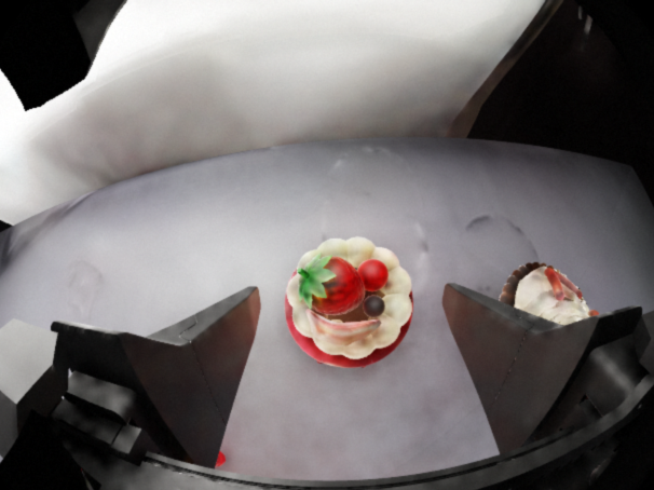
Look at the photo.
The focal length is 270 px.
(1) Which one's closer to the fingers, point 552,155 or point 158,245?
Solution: point 158,245
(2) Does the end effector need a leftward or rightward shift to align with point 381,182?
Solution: right
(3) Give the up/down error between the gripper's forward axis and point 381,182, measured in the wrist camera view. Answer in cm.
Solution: up by 3.7 cm
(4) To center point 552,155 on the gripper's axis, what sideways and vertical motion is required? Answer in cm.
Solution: right by 23.7 cm and up by 8.3 cm
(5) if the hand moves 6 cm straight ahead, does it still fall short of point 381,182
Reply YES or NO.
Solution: YES
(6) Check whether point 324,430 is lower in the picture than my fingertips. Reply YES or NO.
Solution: YES
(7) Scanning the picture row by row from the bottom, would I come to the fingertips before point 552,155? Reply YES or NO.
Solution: YES
